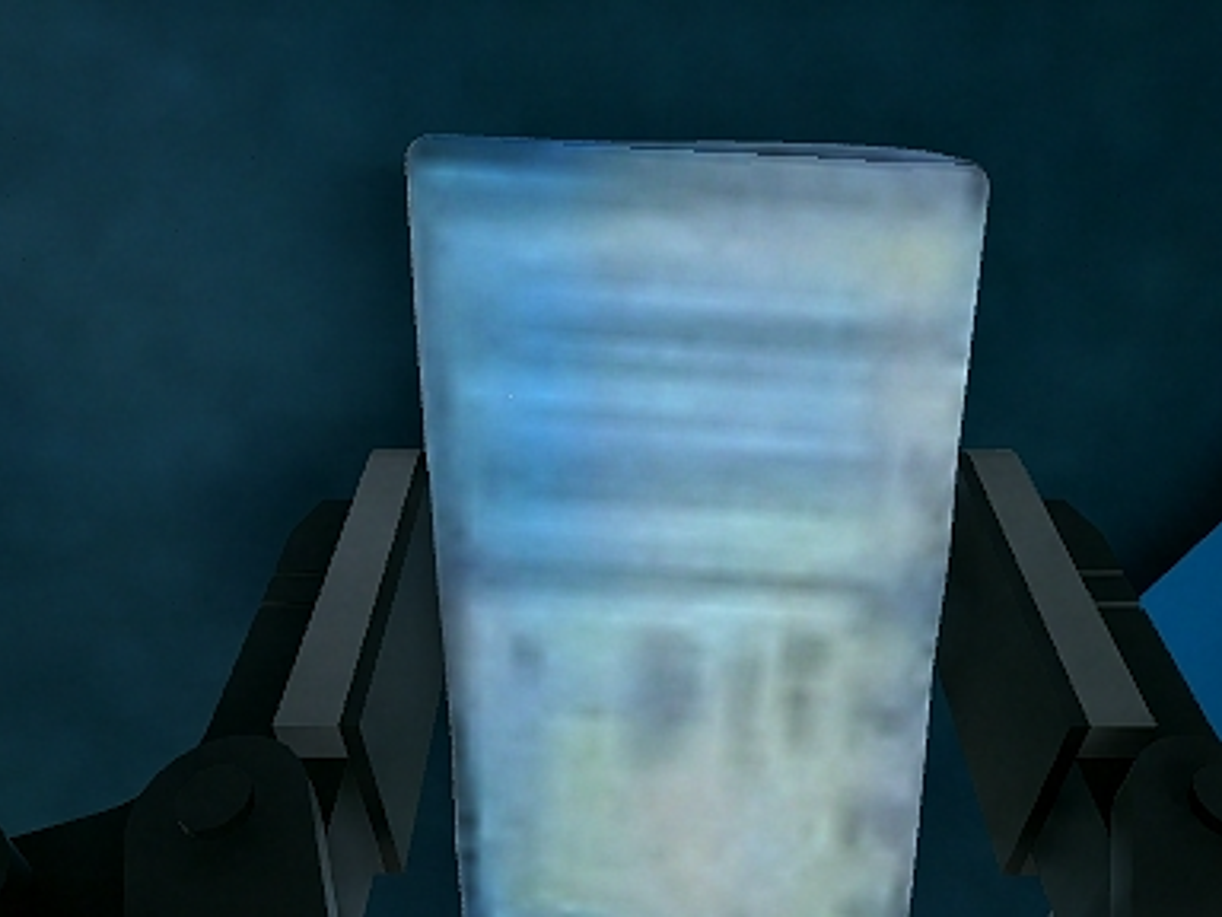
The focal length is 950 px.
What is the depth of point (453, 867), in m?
0.154
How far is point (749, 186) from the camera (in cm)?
8.7
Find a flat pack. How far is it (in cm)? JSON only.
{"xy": [609, 469], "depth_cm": 9.6}
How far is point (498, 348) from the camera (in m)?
0.092
